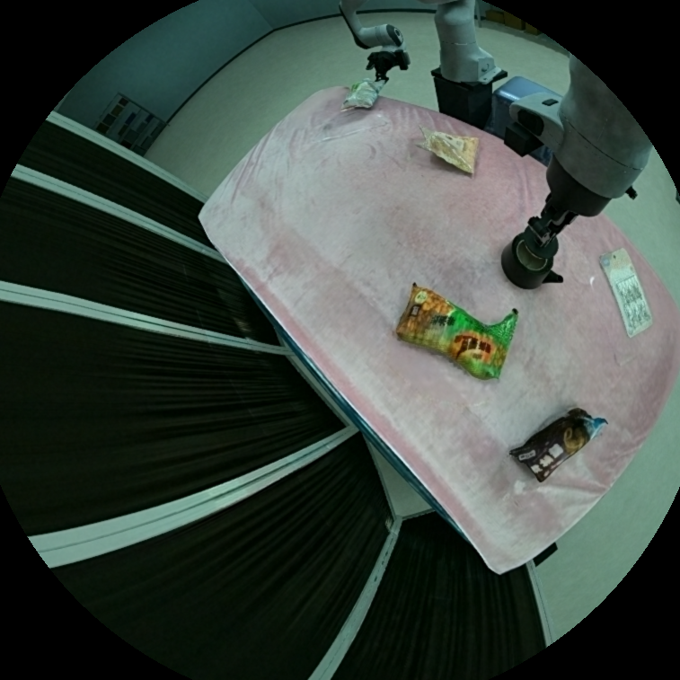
camera to the spot at pixel x=489, y=112 distance pls
(Unit: cm) Say it as you would aloud.

fifty-two centimetres

Next, the distance between the spot at pixel x=534, y=242 and the dark brown snack bag near x=538, y=446. (Unit: cm) Say it as you would aloud.

thirty-three centimetres

what is distance of the dark brown snack bag near x=538, y=446 to the camera
(Unit: cm) Say it as you would aloud.

thirty-one centimetres

Depth reading at the spot at pixel x=459, y=154? (Unit: cm) Say it as you would aloud.

thirty-nine centimetres

How far away from the viewer does the spot at pixel x=537, y=472 sit? (Unit: cm) Say it as you would aloud.

thirty centimetres

I need to know which of the spot at pixel x=561, y=169 and the spot at pixel x=498, y=325 is farther from the camera.

the spot at pixel x=498, y=325

Between the spot at pixel x=457, y=352 and the spot at pixel x=534, y=242, which is further from where the shot was taken?

the spot at pixel x=457, y=352

